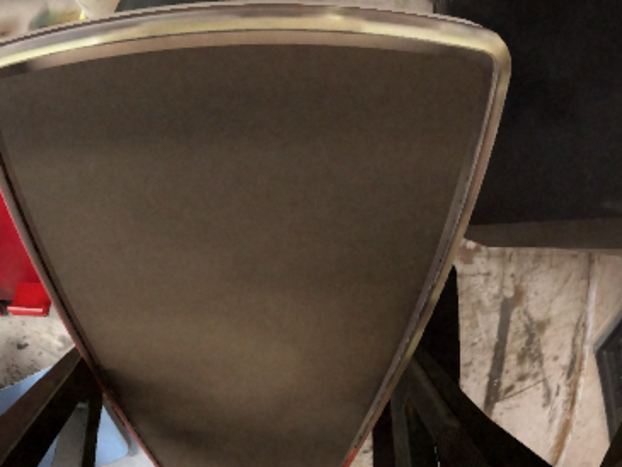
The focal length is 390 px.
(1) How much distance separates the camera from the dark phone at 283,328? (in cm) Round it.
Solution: 8 cm
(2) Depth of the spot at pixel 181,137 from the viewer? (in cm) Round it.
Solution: 5 cm
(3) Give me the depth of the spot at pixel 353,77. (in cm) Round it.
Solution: 5 cm
